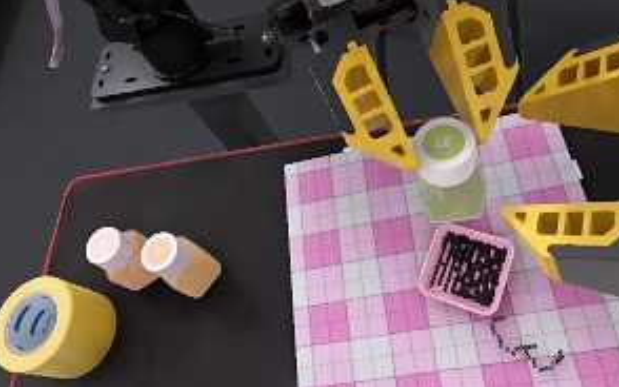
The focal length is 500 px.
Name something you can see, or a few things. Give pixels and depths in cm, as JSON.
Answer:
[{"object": "yellow tape roll", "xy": [62, 339], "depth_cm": 35.4}, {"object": "small jar", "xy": [443, 211], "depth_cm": 25.5}, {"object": "pink square bead tray", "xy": [476, 308], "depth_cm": 31.9}]

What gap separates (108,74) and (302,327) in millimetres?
331

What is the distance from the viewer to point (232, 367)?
0.361m

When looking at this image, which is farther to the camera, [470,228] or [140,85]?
[140,85]

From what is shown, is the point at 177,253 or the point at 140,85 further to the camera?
the point at 140,85

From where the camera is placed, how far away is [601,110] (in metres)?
0.249

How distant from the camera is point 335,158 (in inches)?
15.85

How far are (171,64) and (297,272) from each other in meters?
0.229

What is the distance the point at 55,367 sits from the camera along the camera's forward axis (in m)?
0.363

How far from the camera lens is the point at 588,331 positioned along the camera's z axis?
0.299m

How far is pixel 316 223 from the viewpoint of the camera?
15.02 inches

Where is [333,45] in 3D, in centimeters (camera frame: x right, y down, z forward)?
(1.1, -6.3, 21.1)

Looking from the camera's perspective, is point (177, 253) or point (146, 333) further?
point (146, 333)

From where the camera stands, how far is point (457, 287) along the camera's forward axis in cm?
32.8

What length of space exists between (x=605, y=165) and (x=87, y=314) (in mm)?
384

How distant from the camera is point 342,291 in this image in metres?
0.355

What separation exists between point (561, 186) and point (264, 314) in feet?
0.751

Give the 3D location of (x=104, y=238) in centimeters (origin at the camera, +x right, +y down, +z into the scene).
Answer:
(-14.8, 3.2, 37.1)
